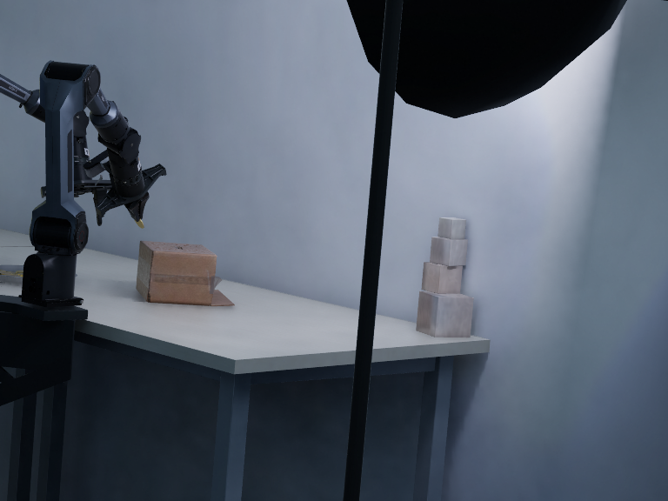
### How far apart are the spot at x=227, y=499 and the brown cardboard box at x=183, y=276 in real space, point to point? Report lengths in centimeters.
63 centimetres.

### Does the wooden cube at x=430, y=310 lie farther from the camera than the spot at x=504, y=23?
Yes.

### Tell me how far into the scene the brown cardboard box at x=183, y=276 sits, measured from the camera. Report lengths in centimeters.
434 centimetres.

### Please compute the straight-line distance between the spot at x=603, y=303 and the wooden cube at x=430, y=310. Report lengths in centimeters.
37 centimetres.

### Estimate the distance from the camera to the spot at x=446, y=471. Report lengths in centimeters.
431 centimetres.

